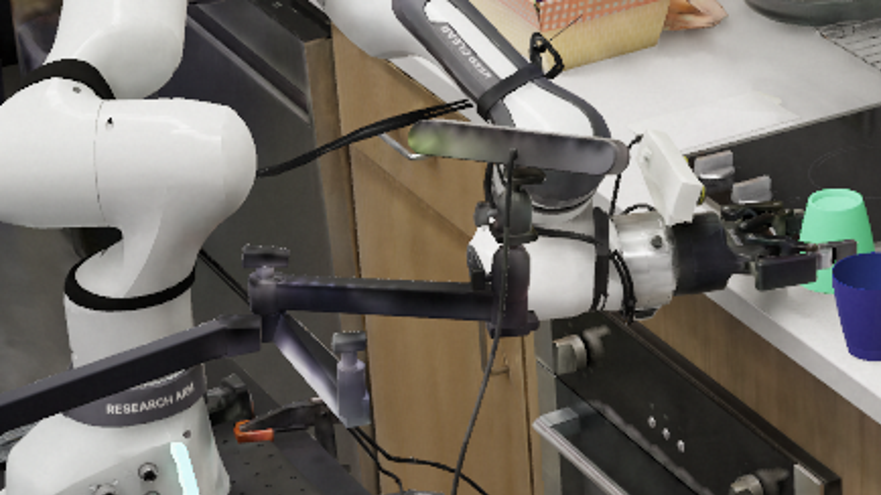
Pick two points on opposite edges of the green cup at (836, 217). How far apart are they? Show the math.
Actual size ≈ 5.9 cm
Edges: (806, 211), (868, 224)
Apparent size = √((868 - 806)² + (224 - 211)²) = 63 px
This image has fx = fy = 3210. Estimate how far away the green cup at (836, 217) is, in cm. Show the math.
Depth = focal length · actual size / apparent size = 3210 · 5.9 / 63 = 300.6 cm
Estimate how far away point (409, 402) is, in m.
3.981
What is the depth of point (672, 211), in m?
2.900
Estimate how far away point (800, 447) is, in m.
3.057
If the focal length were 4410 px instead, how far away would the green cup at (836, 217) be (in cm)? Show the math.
Depth = focal length · actual size / apparent size = 4410 · 5.9 / 63 = 413.0 cm
